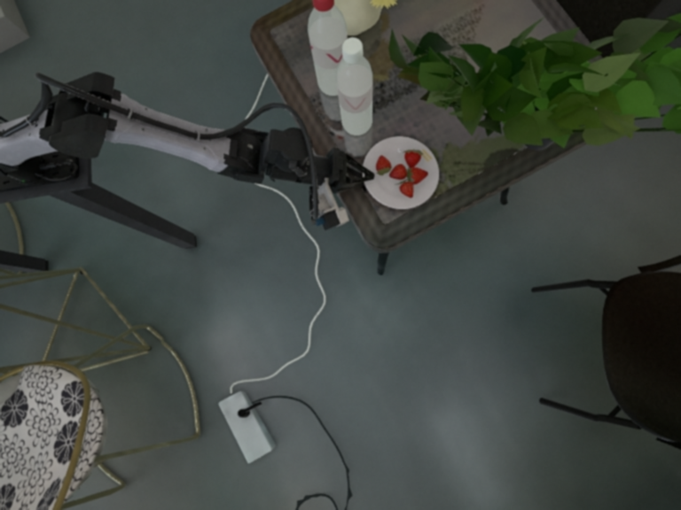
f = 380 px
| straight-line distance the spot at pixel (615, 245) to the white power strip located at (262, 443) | 146 centimetres |
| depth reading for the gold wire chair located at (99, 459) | 92 centimetres |
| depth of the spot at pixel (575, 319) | 135 centimetres |
